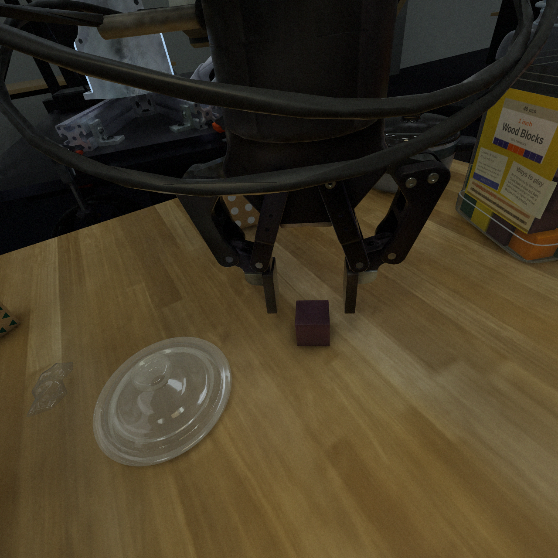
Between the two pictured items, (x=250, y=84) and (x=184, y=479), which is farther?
(x=184, y=479)

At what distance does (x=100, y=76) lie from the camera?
69 millimetres

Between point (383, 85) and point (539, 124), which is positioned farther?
point (539, 124)

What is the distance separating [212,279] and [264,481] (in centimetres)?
19.2

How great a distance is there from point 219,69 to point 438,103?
8.4cm

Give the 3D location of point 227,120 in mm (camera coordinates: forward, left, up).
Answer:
(133, 22, 68)

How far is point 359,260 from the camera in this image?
0.182 m

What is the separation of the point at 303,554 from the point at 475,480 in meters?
0.098

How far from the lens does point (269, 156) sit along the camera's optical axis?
0.150 metres

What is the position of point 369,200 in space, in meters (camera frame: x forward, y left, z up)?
(0.408, -0.120, 0.104)

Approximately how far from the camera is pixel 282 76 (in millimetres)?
106

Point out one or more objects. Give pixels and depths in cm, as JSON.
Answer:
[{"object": "clear round plastic lid", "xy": [185, 379], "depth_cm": 20.7}, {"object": "dark purple block", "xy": [312, 331], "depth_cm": 22.8}]

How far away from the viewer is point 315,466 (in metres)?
0.176

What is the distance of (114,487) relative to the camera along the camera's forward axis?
179mm

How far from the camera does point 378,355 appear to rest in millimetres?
228

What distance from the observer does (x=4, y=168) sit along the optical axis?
1.785 feet

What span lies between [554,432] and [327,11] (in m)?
0.238

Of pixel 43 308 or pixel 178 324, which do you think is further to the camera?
pixel 43 308
